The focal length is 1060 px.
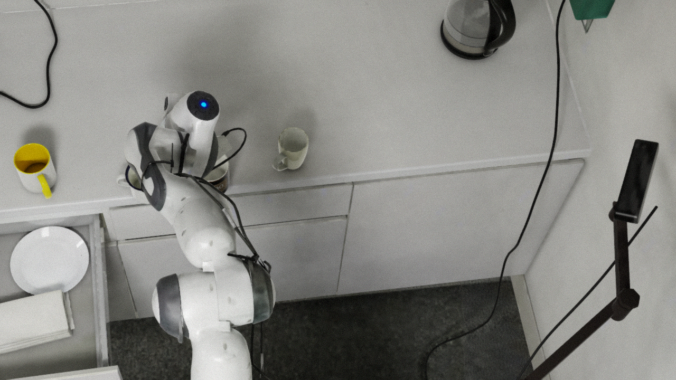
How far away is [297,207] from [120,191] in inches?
17.68

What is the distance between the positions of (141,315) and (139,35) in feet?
2.907

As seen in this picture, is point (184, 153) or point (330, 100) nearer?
point (184, 153)

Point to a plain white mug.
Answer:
(296, 143)

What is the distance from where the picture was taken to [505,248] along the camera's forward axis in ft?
10.190

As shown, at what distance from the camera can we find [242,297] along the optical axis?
6.093 ft

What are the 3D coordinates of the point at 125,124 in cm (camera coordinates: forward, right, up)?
(258.6, -52.0, 16.1)

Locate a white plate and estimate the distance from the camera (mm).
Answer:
(66, 252), 2621 mm

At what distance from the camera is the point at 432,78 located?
8.895 feet

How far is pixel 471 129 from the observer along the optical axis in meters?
2.646

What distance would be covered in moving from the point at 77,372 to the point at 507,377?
145.7 centimetres

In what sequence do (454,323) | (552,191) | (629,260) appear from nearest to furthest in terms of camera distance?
(629,260)
(552,191)
(454,323)

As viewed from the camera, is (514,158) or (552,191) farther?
(552,191)

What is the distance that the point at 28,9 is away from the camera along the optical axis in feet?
8.931

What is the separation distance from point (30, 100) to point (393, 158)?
2.966 feet

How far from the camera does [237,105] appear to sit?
2633mm

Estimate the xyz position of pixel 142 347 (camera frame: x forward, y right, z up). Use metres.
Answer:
(3.252, -0.602, -0.485)

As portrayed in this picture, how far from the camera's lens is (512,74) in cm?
273.4

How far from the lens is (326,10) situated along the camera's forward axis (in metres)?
2.792
